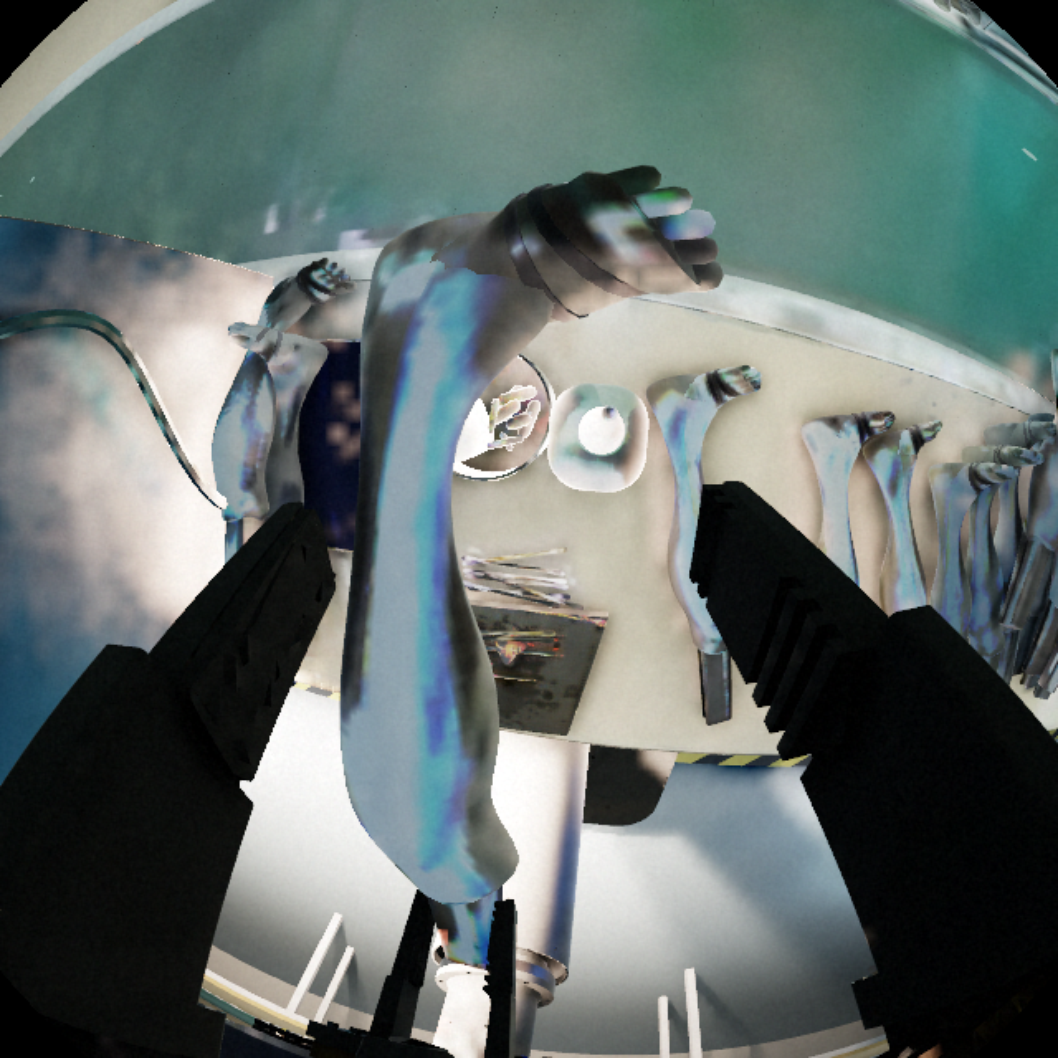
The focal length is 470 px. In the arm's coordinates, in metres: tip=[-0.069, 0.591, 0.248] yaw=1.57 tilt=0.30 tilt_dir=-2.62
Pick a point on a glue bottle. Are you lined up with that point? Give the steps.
Glue bottle: pixel (576, 458)
Going straight down, the gripper lands at: (567, 448)
Offset right in the image: about 0.004 m
Offset up in the image: about -0.005 m
Image right, in the arm's axes = (cos(yaw), sin(yaw)) = (cos(1.57), sin(1.57)) = (0.001, 1.000)
Image up, in the arm's axes = (-sin(yaw), cos(yaw)) = (-1.000, 0.001)
Move = offset right * image right + offset up * image up = 0.004 * (0.001, 1.000) + (-0.005) * (-1.000, 0.001) = (0.005, 0.004) m
New position = tip + move = (-0.069, 0.591) + (0.005, 0.004) = (-0.064, 0.595) m
Length of the move = sqrt(0.005^2 + 0.004^2) = 0.006 m
Lined up (within 0.02 m)? 0.006 < 0.02, so yes
